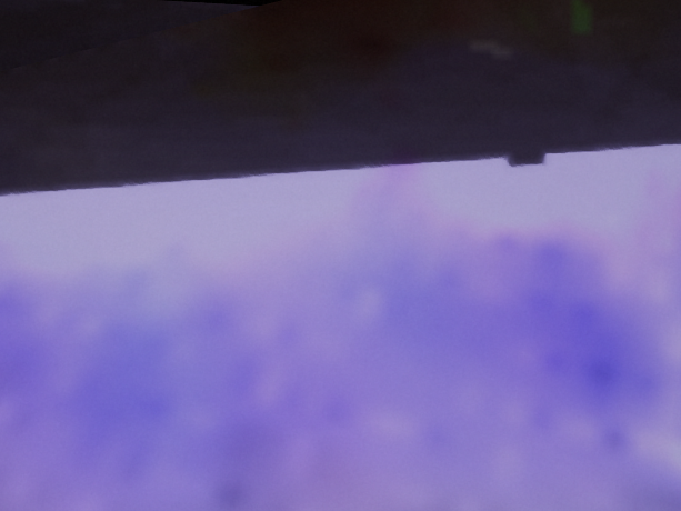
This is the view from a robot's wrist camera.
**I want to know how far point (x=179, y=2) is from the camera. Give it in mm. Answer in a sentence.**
It's about 200 mm away.

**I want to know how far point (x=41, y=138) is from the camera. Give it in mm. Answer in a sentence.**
It's about 138 mm away.

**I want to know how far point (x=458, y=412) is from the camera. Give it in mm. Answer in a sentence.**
It's about 121 mm away.

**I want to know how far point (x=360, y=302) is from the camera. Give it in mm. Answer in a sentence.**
It's about 128 mm away.

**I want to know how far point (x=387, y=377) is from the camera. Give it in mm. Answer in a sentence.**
It's about 123 mm away.

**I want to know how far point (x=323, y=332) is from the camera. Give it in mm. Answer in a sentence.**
It's about 125 mm away.

